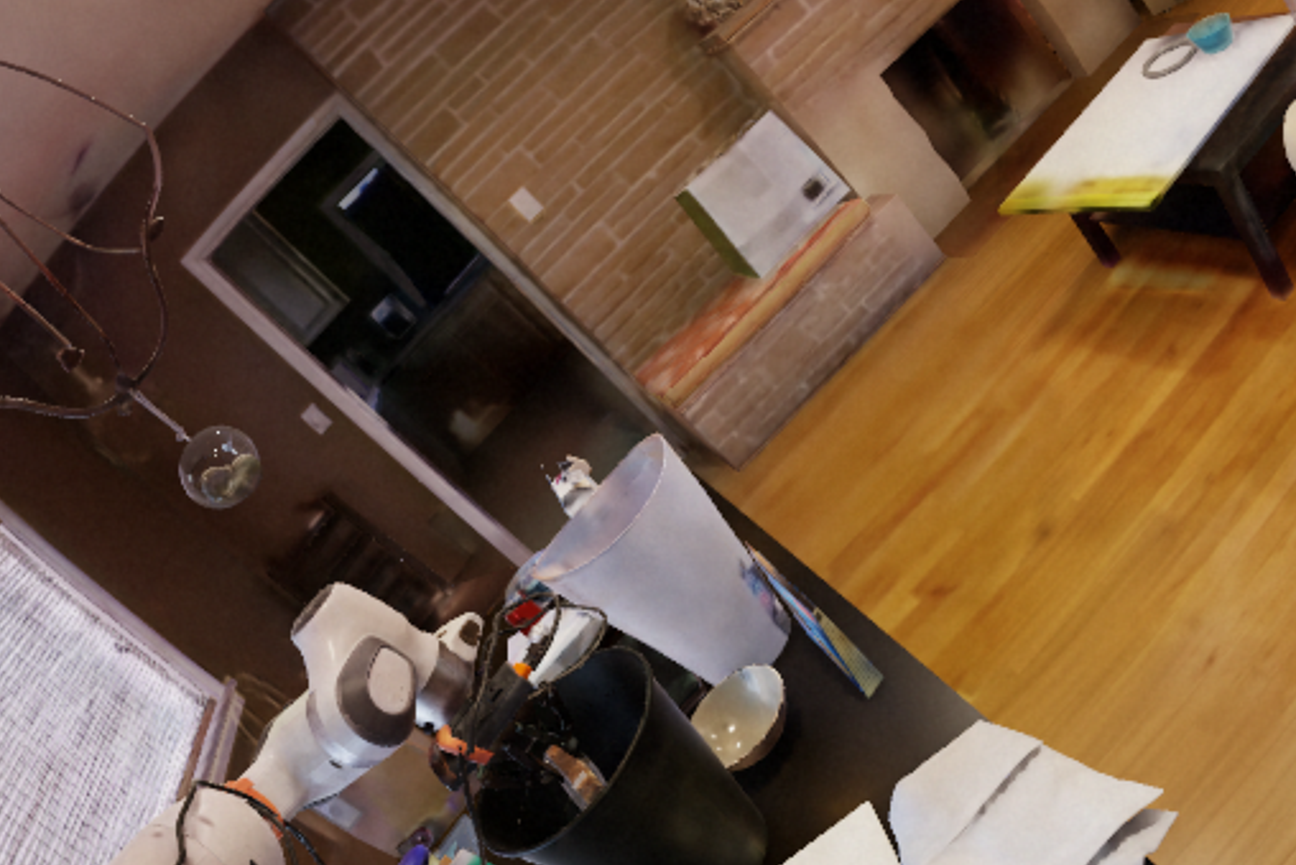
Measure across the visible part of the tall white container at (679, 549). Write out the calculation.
Real size: about 34.9 cm
Edge pixels: (589, 500), (773, 660)
Size in the image = sqrt((773 - 589)^2 + (660 - 500)^2) = 244 px
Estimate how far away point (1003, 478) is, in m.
2.48
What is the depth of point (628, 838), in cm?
96.2
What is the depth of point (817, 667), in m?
1.27
